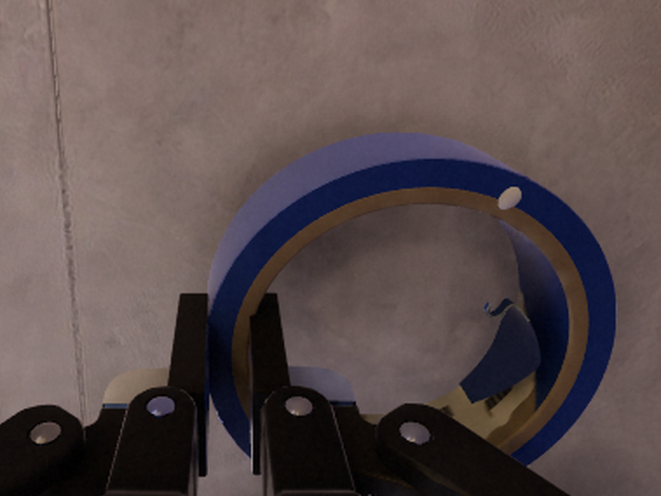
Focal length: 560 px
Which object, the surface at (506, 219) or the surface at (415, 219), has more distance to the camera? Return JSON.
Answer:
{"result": "surface at (415, 219)"}
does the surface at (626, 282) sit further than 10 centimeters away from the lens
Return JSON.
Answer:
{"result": true}
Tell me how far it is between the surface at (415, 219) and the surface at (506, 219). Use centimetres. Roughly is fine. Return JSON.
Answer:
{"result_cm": 5}
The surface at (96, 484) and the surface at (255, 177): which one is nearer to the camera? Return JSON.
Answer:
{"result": "surface at (96, 484)"}
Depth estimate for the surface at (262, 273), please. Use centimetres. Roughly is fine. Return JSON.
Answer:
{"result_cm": 12}
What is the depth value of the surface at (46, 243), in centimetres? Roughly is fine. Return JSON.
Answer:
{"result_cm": 16}
